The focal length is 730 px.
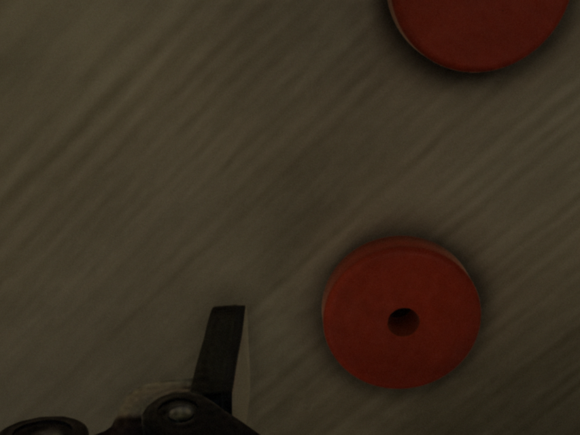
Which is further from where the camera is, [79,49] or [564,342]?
[564,342]

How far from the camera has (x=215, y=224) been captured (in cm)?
17.1

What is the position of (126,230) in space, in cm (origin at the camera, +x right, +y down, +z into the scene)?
(-3.8, 0.3, 17.2)

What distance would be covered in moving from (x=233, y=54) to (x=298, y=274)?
0.177ft

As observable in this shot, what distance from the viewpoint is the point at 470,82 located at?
0.527ft

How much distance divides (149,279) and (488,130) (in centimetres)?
8.6

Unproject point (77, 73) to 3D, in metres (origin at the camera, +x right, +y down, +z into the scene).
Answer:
(-0.046, -0.031, 0.160)

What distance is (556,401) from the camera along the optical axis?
18.8 centimetres

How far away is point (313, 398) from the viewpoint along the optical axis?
0.613 ft

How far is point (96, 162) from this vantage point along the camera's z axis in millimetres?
166

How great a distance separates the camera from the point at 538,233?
0.172 meters

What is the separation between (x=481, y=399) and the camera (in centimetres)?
18.7

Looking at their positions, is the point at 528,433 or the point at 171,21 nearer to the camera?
the point at 171,21

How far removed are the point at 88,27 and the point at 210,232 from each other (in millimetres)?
53

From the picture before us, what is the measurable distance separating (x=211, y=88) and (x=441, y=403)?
0.098 metres

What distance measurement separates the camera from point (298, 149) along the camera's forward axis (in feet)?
0.543
